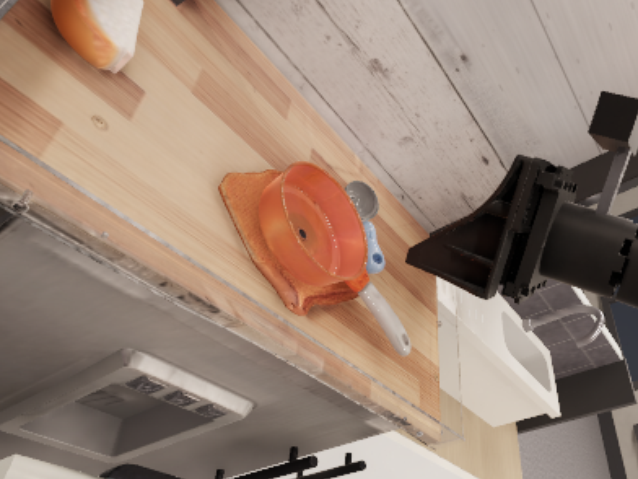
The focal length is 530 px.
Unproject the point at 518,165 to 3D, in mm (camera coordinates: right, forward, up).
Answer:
(132, 341, 49)

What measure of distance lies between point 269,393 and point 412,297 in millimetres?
167

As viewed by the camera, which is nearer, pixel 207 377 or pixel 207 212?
pixel 207 212

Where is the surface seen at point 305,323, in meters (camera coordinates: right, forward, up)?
(-0.007, 0.382, -0.061)

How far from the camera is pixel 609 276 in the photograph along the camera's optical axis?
0.32 m

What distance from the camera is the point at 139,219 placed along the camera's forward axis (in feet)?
1.04

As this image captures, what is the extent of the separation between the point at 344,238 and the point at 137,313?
15.5 centimetres

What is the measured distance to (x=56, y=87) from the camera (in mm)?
318

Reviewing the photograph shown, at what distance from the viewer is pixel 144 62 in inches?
14.79

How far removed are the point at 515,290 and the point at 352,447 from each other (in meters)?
0.36

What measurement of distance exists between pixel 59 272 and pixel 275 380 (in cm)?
16.5

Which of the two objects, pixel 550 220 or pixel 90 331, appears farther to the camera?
pixel 90 331

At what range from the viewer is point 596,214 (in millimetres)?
339

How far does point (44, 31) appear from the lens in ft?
1.08

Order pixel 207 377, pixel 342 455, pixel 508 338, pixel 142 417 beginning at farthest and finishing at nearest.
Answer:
pixel 508 338
pixel 342 455
pixel 142 417
pixel 207 377

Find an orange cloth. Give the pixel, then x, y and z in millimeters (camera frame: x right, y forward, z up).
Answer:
(241,189), at (-46, 382, 30)

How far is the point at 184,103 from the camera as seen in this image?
0.39 m

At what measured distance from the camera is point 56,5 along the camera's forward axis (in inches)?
13.03
